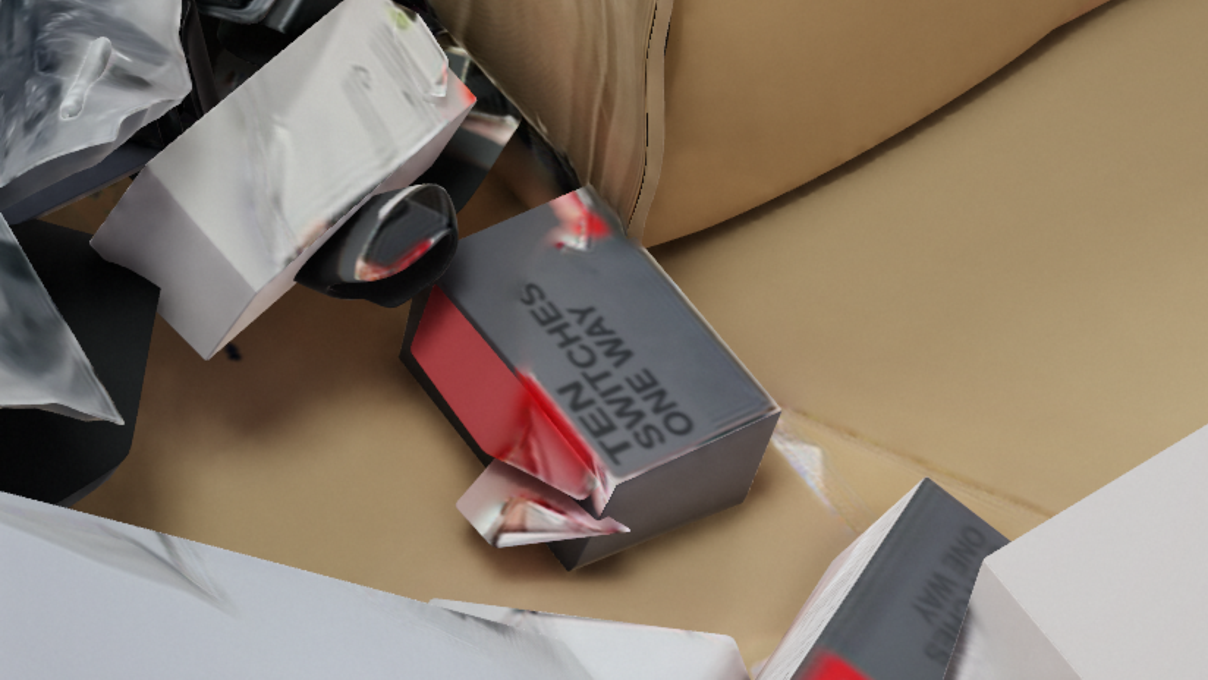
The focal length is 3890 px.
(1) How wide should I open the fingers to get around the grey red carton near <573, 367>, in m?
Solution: Roughly 0.074 m
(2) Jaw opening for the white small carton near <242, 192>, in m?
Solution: Roughly 0.043 m
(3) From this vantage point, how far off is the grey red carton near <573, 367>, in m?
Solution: Roughly 1.003 m
